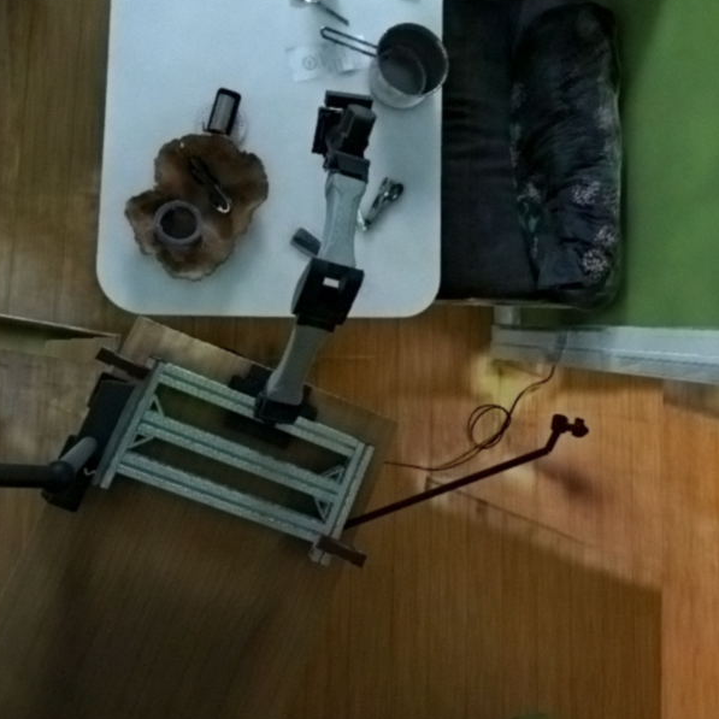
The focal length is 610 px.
Distance of the black bolster at x=577, y=261 from the lens? Use metres.

~1.54 m

What distance is the surface at x=240, y=280 from the camera at? Use metres.

~1.33 m

What's the 3D distance the silver metal pot at x=416, y=70 to the brown wooden tray at x=220, y=241? Use metres.

~0.63 m

What distance is the silver metal pot at x=416, y=70 from the camera at? Use metres.

~1.39 m

How far from the camera would you say the brown wooden tray at x=220, y=241 is? Use metres.

~1.28 m

Distance of the surface at x=275, y=653 from the lens? Use metres.

~1.39 m

is the surface at x=80, y=637 closer than 0.7 m to the camera
(Y/N)

N

What's the range from the camera to the surface at x=454, y=254? Use metres.

~1.68 m

